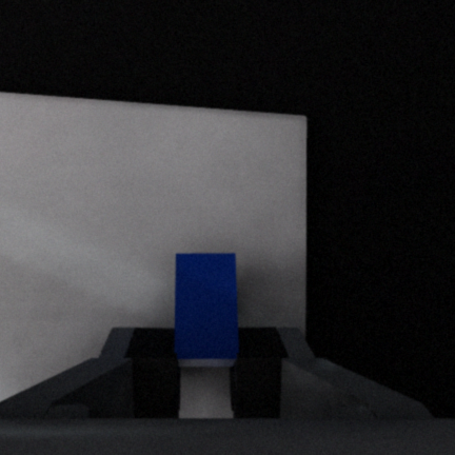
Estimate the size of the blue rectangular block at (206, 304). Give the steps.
Actual size ≈ 2.3 cm
Edge pixels: (206, 252), (206, 366)
Size in the image = 366 - 252 = 114 px
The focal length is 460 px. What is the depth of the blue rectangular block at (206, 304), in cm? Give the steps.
Distance = focal length * actual size / size in the image = 460 * 2.3 / 114 = 9.3 cm
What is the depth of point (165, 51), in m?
0.15
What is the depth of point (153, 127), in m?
0.14
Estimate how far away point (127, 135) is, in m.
0.14
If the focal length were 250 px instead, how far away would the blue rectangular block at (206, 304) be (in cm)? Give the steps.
Distance = focal length * actual size / size in the image = 250 * 2.3 / 114 = 5.0 cm
